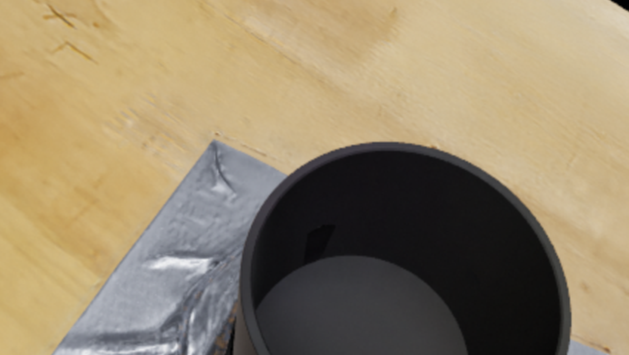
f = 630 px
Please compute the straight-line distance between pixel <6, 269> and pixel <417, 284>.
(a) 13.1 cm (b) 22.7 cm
a
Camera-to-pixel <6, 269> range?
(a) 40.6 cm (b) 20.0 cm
b
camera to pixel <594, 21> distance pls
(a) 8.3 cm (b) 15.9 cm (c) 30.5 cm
c
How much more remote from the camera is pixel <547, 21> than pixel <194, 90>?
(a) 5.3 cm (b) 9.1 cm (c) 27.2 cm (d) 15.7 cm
a
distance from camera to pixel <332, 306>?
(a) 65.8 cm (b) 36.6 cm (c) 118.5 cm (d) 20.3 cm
d
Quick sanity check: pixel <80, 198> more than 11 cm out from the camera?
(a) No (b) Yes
b
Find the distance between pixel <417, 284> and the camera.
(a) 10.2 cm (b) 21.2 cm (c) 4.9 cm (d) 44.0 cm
b
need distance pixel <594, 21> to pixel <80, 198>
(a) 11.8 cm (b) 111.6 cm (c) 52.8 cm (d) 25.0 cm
d
